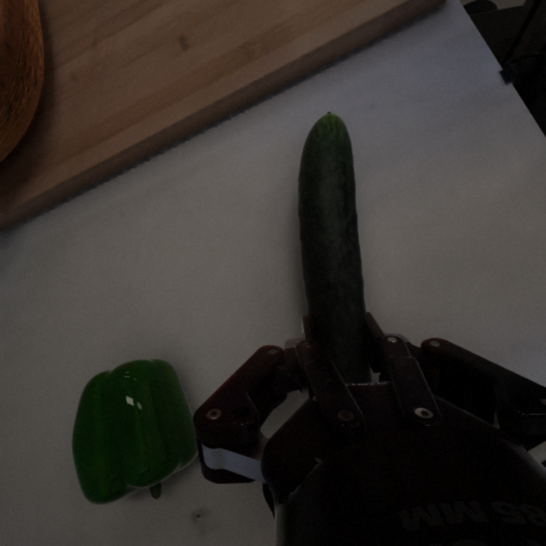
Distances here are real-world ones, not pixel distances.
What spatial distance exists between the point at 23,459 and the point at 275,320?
10.37 inches

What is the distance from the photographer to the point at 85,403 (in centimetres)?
20.1

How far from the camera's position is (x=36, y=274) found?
1.051 ft

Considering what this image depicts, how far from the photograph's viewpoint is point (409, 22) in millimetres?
271

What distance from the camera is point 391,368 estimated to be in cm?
13.0

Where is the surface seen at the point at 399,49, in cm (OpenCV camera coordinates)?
(10.9, -19.1, 26.8)

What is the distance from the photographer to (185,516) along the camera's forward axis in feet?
0.772

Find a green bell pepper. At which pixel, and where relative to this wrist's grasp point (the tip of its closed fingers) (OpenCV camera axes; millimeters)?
(129, 409), offset (-132, 49, -12)

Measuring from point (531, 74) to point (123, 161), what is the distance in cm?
73.9

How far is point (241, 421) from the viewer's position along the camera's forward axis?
11.1 cm

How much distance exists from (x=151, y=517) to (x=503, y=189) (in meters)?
0.361

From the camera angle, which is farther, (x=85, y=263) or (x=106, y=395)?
(x=85, y=263)

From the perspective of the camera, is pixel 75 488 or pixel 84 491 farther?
pixel 75 488

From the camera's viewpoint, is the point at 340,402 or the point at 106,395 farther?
the point at 106,395

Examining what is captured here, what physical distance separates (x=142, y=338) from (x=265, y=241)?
0.138 meters

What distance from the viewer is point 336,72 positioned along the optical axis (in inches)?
10.98

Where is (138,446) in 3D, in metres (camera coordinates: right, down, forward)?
(-0.082, 0.105, 0.190)

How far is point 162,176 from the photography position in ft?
1.000

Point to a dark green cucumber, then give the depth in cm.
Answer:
[339, 343], 18.3 cm
